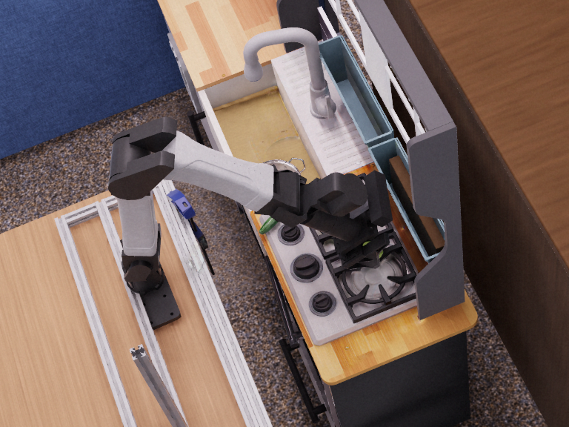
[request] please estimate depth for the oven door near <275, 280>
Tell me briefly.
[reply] The oven door near <275, 280> sits 2.28 m from the camera.
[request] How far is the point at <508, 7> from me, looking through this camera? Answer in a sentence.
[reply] From the lens, the point at <508, 7> is about 2.18 m away.
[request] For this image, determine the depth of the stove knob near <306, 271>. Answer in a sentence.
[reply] The range from the camera to the stove knob near <306, 271> is 2.19 m.
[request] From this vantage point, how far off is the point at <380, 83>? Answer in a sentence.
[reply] Judging by eye, the point at <380, 83> is 2.08 m from the camera.
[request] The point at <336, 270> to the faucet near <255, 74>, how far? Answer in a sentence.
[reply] The distance separating the point at <336, 270> and the faucet near <255, 74> is roughly 0.40 m.
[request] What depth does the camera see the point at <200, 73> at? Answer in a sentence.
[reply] Looking through the camera, the point at <200, 73> is about 2.49 m away.
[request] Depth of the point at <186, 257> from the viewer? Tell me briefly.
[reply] The point at <186, 257> is at a depth of 2.25 m.
